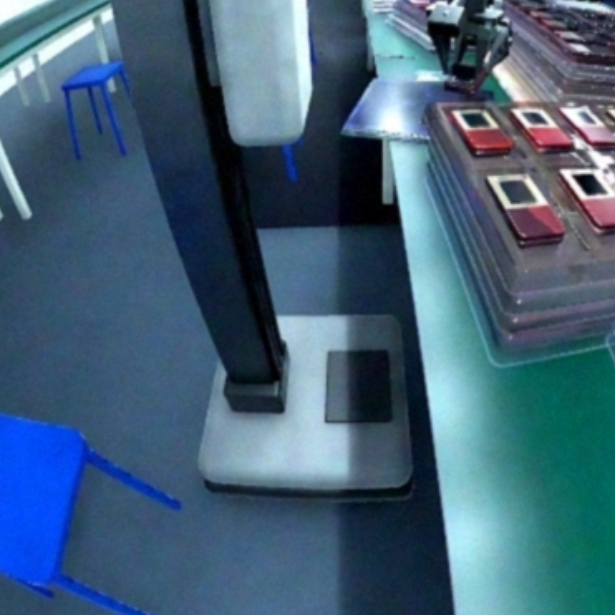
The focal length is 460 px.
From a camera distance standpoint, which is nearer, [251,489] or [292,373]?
[251,489]

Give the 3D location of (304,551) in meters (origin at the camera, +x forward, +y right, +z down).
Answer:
(1.010, -0.024, 0.582)

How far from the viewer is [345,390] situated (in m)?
1.070

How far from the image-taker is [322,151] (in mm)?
2163

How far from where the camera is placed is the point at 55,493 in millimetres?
684

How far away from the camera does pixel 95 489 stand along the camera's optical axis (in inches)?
44.95

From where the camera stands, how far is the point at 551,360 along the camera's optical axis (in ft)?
1.401

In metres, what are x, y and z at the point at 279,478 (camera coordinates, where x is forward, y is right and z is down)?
(0.967, -0.067, 0.371)

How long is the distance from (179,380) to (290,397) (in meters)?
0.449

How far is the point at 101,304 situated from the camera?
1.609 m

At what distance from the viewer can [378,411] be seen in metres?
1.023

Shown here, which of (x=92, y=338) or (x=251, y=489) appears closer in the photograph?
(x=251, y=489)

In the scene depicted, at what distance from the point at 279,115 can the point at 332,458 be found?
2.372ft

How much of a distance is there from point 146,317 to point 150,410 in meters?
0.371

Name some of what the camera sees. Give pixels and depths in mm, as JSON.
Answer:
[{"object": "phone", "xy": [529, 121], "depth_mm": 525}]

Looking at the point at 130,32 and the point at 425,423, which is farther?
the point at 425,423

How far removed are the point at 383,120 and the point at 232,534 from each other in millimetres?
992

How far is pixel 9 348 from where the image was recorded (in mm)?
1491
